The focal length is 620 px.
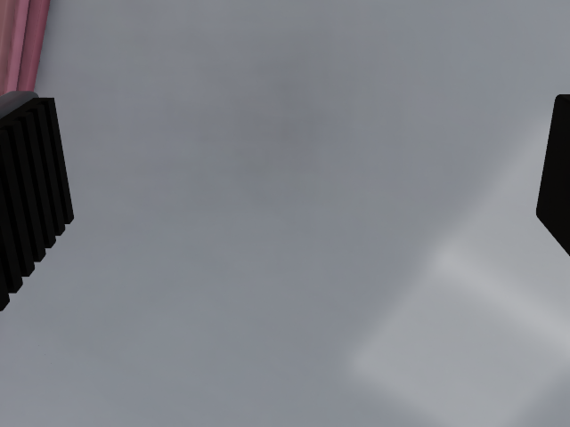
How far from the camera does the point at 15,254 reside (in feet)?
0.27

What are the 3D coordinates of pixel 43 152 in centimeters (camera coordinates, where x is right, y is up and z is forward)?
(-3.5, 0.9, 9.1)

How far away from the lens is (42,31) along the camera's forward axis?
0.658ft

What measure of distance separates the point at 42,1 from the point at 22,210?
135mm

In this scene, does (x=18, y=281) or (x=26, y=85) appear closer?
(x=18, y=281)

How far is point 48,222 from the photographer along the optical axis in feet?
0.30

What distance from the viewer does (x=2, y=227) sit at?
3.06 inches

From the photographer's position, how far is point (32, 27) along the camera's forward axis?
0.650ft

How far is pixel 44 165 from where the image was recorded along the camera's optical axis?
92 millimetres

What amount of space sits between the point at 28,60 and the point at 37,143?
0.428ft

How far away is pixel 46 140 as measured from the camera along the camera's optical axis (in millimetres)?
92

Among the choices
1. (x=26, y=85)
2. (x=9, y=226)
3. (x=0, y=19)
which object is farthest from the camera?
(x=26, y=85)

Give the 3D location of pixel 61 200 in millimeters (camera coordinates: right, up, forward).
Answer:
(-35, 2, 99)

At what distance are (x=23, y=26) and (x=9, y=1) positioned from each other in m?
0.01

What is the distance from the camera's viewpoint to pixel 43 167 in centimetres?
9.2

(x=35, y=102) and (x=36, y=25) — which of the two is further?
(x=36, y=25)
